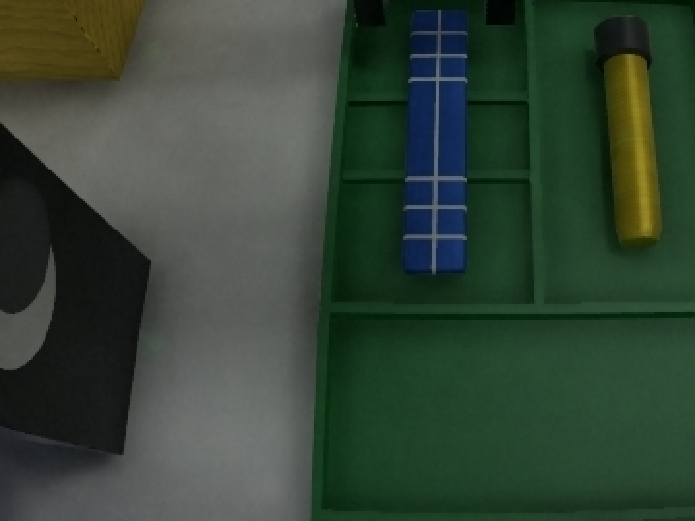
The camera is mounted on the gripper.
Estimate the camera's range to the blue slab at (440, 30). Tell me briefly. Somewhere near 21.2 cm.
Work out how far the surface at (333, 500) is from the camera's viewpoint. Tell me briefly. Roughly 18.1 cm.
What's the distance to the surface at (194, 82) from the camera position? Tell me briefly. Roughly 23.0 cm.
Give me the range from the camera to the surface at (386, 223). Answer in a sentence. The depth is 20.2 cm.
Estimate the distance between the camera and the surface at (541, 332). Answer in a sentence. It's roughly 18.6 cm from the lens.
Depth estimate for the surface at (31, 146), please. Tell me briefly. Around 23.3 cm.
